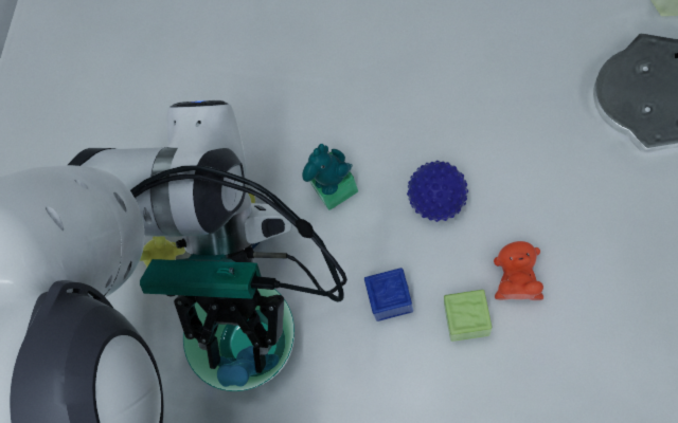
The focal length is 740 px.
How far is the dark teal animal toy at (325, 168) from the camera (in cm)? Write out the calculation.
Real span ~ 6.1 cm
Edges: (315, 184), (338, 150)
Span in pixels = sqrt((338 - 315)**2 + (184 - 150)**2) = 41 px
Distance from the camera = focal length * real span / span in pixels = 740 * 6.1 / 41 = 110.1 cm
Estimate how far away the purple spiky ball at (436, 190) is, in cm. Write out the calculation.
Real span ~ 8.6 cm
Edges: (416, 170), (459, 213)
Span in pixels = sqrt((459 - 416)**2 + (213 - 170)**2) = 61 px
Distance from the camera = focal length * real span / span in pixels = 740 * 8.6 / 61 = 104.3 cm
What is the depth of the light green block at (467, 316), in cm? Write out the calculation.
Real span ~ 6.6 cm
Edges: (464, 291), (471, 338)
Span in pixels = sqrt((471 - 464)**2 + (338 - 291)**2) = 48 px
Distance from the camera = focal length * real span / span in pixels = 740 * 6.6 / 48 = 101.8 cm
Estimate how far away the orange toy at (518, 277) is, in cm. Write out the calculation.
Real span ~ 8.0 cm
Edges: (517, 241), (519, 299)
Span in pixels = sqrt((519 - 517)**2 + (299 - 241)**2) = 58 px
Distance from the camera = focal length * real span / span in pixels = 740 * 8.0 / 58 = 102.1 cm
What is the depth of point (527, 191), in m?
1.080
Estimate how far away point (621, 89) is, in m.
1.094
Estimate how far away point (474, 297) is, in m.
0.983
